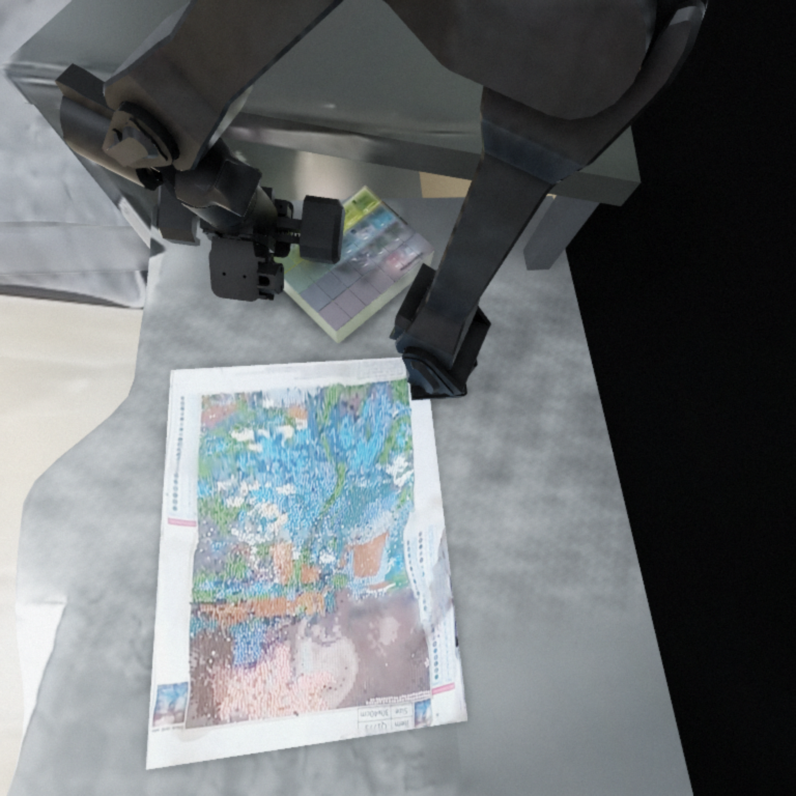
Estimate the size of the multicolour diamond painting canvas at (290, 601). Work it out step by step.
Physical size ≈ 38.9 cm
Opposite edges: (262, 364), (307, 745)
Size in pixels = √((307 − 262)² + (745 − 364)²) = 384 px
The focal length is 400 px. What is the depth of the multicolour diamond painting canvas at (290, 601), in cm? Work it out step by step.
Depth = focal length × physical size ÷ size in pixels = 400 × 38.9 ÷ 384 = 40.5 cm
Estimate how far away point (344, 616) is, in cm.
41.5
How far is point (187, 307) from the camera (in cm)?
50.3
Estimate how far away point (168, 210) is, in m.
0.405
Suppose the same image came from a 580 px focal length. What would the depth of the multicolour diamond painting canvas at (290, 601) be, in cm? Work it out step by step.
Depth = focal length × physical size ÷ size in pixels = 580 × 38.9 ÷ 384 = 58.8 cm
